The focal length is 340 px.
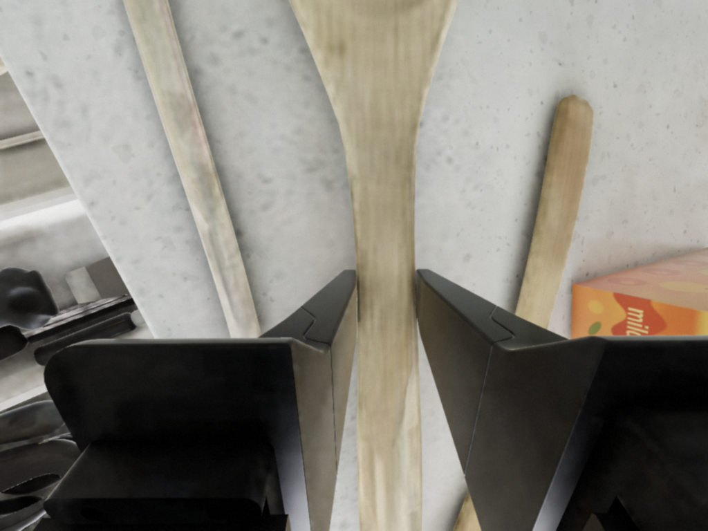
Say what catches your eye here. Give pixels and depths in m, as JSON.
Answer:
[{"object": "wooden utensil", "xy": [392, 48], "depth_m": 0.092}, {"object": "wooden spatula", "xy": [538, 268], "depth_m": 0.159}]

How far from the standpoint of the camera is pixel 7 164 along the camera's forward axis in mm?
208

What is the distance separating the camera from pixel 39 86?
0.304 feet

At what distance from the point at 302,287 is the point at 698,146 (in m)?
0.27

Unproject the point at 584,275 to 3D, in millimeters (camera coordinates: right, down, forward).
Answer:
(131, 6, 190)

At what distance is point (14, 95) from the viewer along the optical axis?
0.20m

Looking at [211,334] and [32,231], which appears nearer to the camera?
[211,334]

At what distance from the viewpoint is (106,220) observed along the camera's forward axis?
10.3cm

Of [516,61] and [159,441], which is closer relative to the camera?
[159,441]

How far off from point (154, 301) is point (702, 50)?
1.049ft

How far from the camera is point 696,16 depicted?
193 millimetres

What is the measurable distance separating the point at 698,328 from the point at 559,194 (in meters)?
0.08

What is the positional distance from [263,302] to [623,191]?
208mm

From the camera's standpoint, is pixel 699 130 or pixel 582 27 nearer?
pixel 582 27

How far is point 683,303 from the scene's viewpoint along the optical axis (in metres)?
0.14

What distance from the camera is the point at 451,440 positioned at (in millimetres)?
171

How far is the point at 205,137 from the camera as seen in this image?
96 mm

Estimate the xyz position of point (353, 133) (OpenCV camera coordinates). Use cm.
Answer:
(0.0, -3.7, 9.4)
